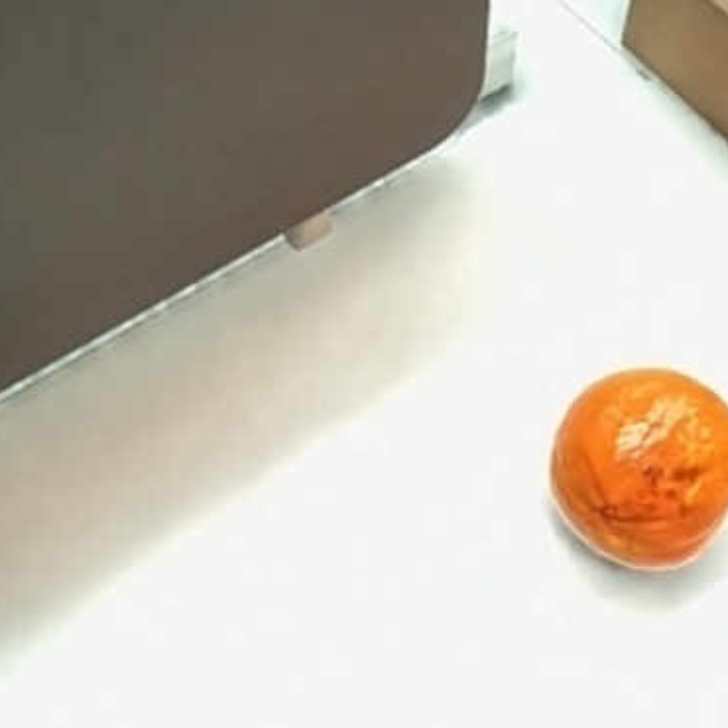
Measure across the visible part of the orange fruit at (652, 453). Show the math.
Actual size ~ 7.5 cm
Opposite edges: (602, 554), (691, 375)
Size in the image = sqrt((691 - 602)**2 + (554 - 375)**2) = 200 px
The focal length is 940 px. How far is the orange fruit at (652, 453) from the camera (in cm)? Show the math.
Depth = focal length * actual size / size in the image = 940 * 7.5 / 200 = 35.2 cm
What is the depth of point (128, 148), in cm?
35.1
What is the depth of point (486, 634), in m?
0.375
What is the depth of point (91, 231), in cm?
37.2
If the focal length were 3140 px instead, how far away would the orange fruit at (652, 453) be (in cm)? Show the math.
Depth = focal length * actual size / size in the image = 3140 * 7.5 / 200 = 117.8 cm
